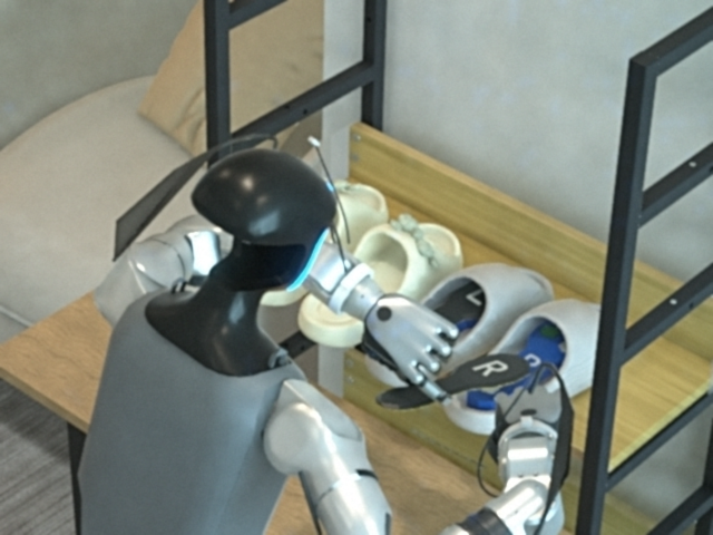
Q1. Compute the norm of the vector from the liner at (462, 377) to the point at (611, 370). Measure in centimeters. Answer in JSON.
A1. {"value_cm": 18}

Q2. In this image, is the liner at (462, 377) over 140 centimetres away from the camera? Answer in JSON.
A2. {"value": true}

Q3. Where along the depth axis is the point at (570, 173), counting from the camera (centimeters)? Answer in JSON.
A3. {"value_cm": 261}

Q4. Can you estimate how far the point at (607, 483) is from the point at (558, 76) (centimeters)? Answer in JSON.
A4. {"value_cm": 51}

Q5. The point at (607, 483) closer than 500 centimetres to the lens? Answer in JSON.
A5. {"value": true}

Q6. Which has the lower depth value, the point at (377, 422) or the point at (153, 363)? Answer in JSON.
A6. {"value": "point at (153, 363)"}

